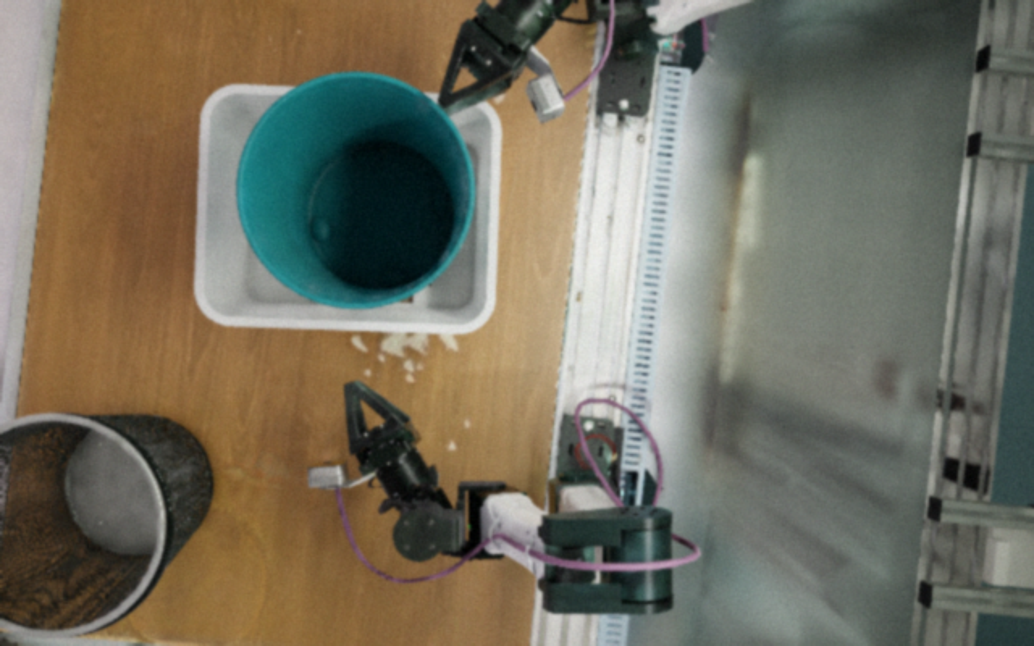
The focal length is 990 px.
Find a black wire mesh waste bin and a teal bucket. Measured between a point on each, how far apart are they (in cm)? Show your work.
Black wire mesh waste bin: pixel (168, 548), depth ~ 105.1 cm
Teal bucket: pixel (322, 222), depth ~ 128.3 cm
Gap across the image ~ 38.8 cm
Depth gap = 128.3 - 105.1 = 23.2 cm
Straight-line distance = sqrt(gap across the image**2 + depth gap**2) = sqrt(38.8**2 + 23.2**2) = 45.2 cm
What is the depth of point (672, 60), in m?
1.340
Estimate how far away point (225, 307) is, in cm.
118.3
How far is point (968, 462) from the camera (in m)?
1.357
